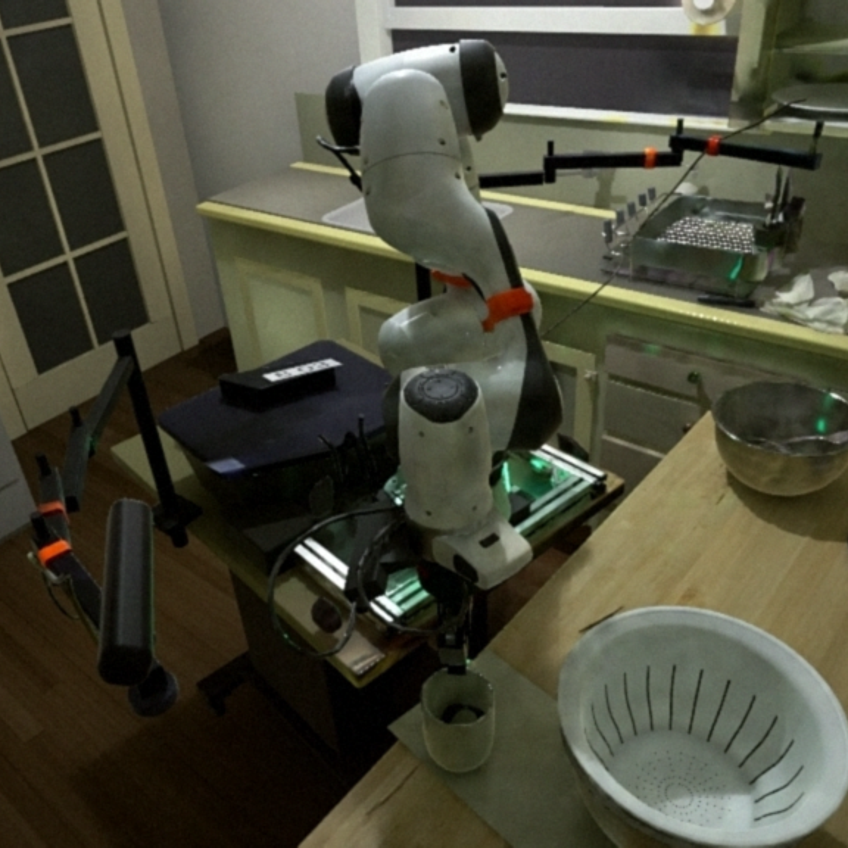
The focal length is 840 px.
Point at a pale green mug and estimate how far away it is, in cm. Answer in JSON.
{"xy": [465, 751], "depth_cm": 91.7}
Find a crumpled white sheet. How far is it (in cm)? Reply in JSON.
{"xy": [825, 317], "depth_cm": 174.6}
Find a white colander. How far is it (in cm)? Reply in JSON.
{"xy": [647, 776], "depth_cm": 91.7}
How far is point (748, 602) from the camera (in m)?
1.128
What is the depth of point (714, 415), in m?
1.302
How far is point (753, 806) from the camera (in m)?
0.873
